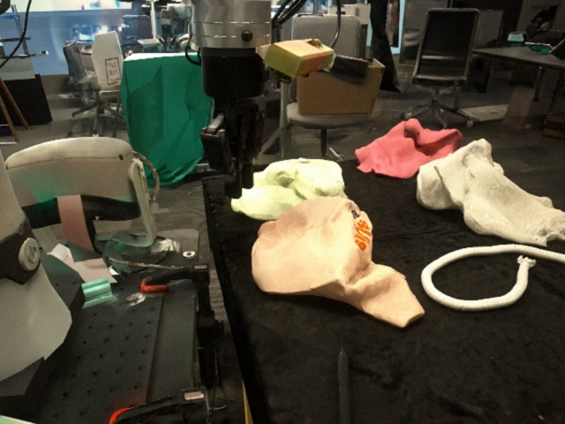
Q1. What's the depth to the white rope at pixel [474, 305]?
(a) 90 cm
(b) 31 cm
(c) 53 cm
A1. c

Q2. Tell me the distance from the camera to the peach cloth at pixel [339, 270].
(a) 34 cm
(b) 51 cm
A2. b

Q3. The white cloth at pixel [485, 185] and the spot at pixel [71, 197]: which of them is farther from the lens?
(a) the white cloth at pixel [485, 185]
(b) the spot at pixel [71, 197]
A3. a

